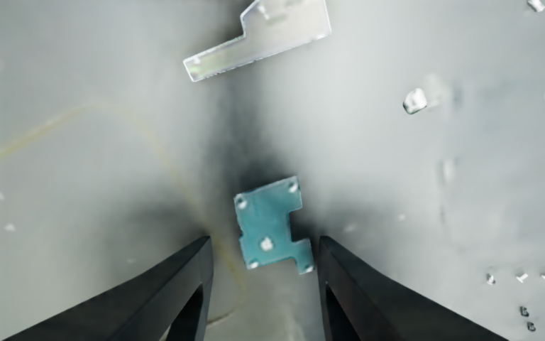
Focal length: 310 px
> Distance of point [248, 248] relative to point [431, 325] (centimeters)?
6.0 cm.
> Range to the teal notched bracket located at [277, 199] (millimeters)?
89 mm.
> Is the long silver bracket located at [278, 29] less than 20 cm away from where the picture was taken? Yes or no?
Yes.
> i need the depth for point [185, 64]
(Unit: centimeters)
7.7 cm.
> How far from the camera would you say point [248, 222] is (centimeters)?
9.2 cm.
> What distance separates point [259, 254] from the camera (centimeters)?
9.7 cm.
